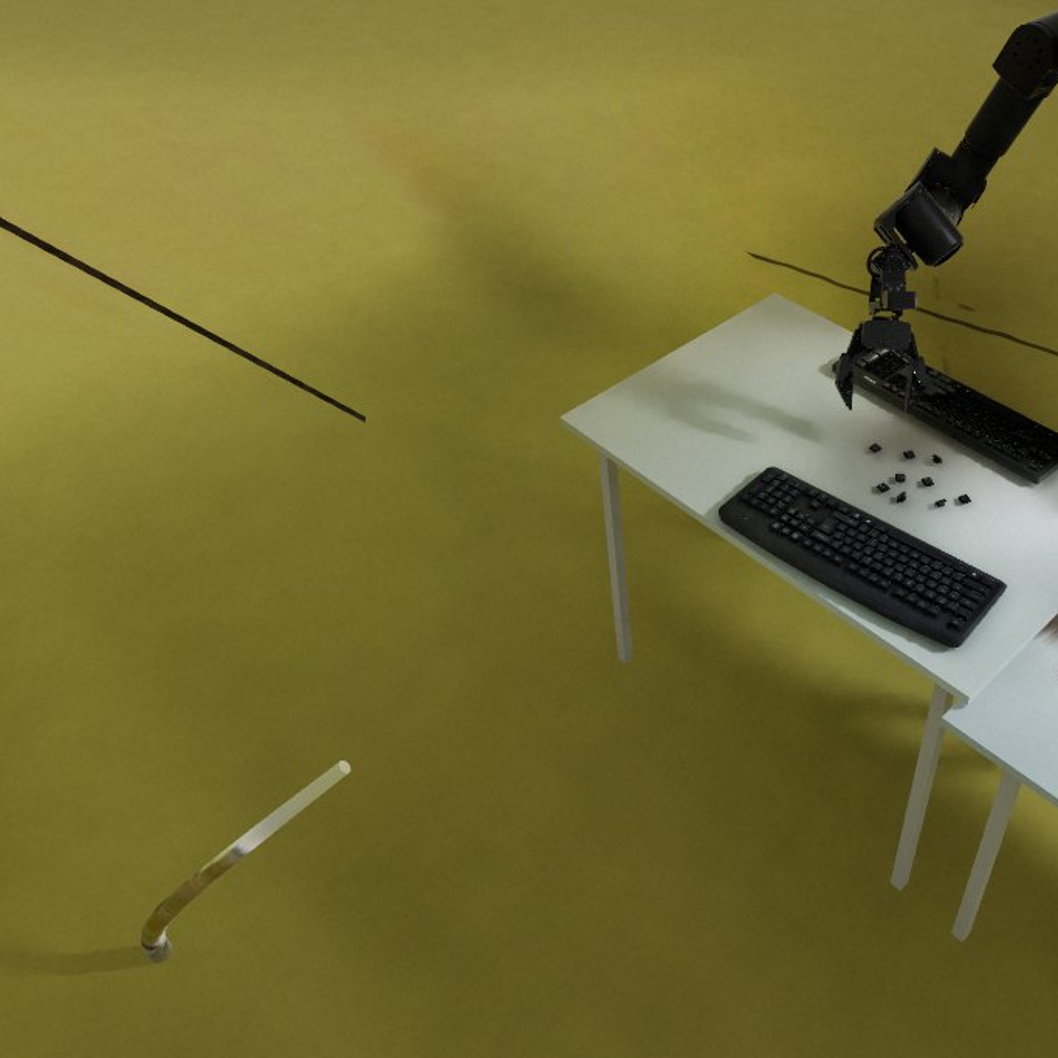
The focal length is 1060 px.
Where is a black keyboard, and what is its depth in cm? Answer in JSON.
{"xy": [874, 550], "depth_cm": 167.3}
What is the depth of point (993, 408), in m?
1.945
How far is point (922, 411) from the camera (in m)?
1.943
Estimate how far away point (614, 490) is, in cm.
209.0
